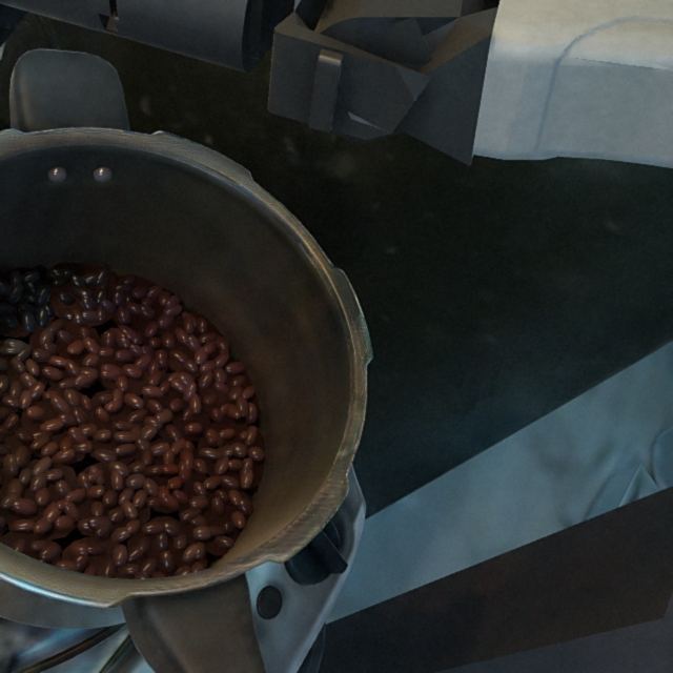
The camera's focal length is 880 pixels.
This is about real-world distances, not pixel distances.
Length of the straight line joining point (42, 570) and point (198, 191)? Around 206 millimetres
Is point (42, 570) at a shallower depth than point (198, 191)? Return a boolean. True
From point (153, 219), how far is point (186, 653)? Around 230 millimetres
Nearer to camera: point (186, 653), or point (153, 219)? Point (186, 653)
